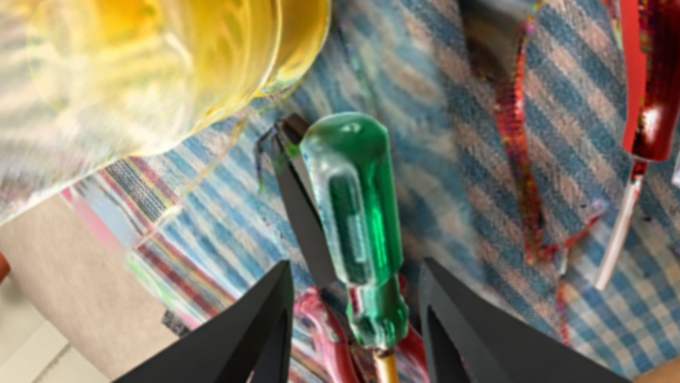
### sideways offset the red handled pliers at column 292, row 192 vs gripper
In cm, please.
2.1 cm to the left, more or less.

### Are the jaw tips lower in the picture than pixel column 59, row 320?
No.

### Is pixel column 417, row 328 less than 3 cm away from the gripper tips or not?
no

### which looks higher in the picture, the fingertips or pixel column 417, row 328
In the picture, the fingertips appear higher than pixel column 417, row 328.

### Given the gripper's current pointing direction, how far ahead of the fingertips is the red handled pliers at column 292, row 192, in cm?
2.3 cm forward.

